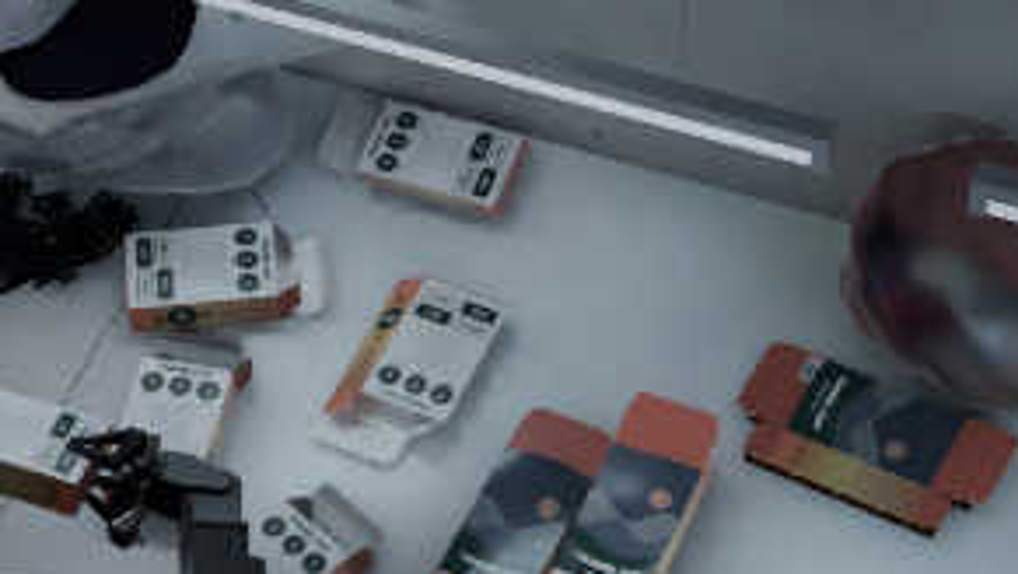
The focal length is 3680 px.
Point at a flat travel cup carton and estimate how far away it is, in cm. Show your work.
Position in the image: (897, 439)
Opposite edges: (741, 394), (990, 493)
Apparent span = sqrt((990 - 741)**2 + (493 - 394)**2) = 268 px
Physical span ~ 32.9 cm
Depth = focal length * physical span / apparent span = 3680 * 32.9 / 268 = 451.8 cm
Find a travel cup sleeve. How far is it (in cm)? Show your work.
Position in the image: (666, 439)
Opposite edges: (587, 498), (681, 542)
Apparent span = sqrt((681 - 587)**2 + (542 - 498)**2) = 104 px
Physical span ~ 12.4 cm
Depth = focal length * physical span / apparent span = 3680 * 12.4 / 104 = 438.8 cm
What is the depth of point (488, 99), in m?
4.747
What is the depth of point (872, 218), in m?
4.365
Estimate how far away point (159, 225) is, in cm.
475.0
